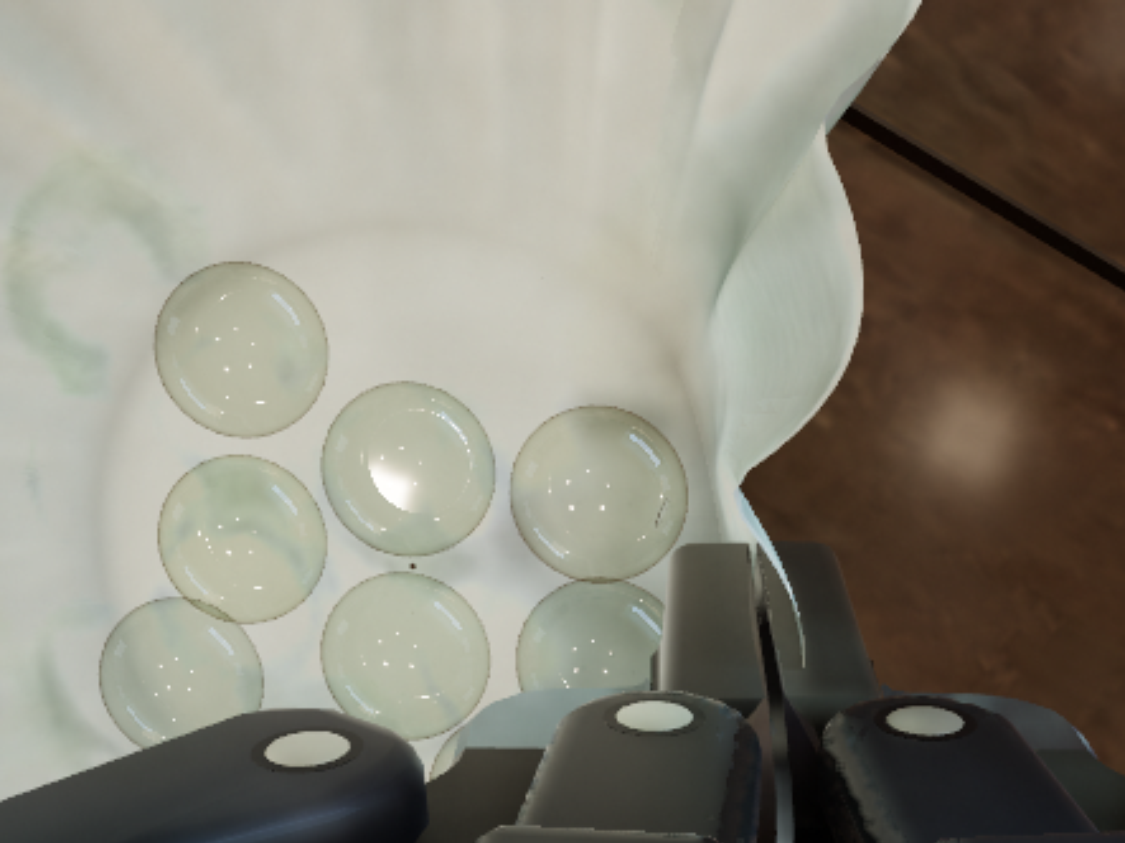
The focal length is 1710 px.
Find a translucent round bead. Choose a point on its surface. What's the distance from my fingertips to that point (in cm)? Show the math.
Where the fingertips would meet: at (750, 669), depth ≈ 14.2 cm
Translucent round bead: at (242, 552), depth ≈ 17.4 cm
Forward = object depth - fingertip depth = 17.4 - 14.2 = 3.2 cm
Right of the fingertips ≈ -5.0 cm
Down from the fingertips ≈ -0.8 cm
Straight-line distance = √(forward² + right² + down²) = √(3.2² + (-5.0)² + (-0.8)²) = 6.0 cm
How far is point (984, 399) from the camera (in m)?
0.24
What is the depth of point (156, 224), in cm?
17.2
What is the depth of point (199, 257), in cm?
17.6
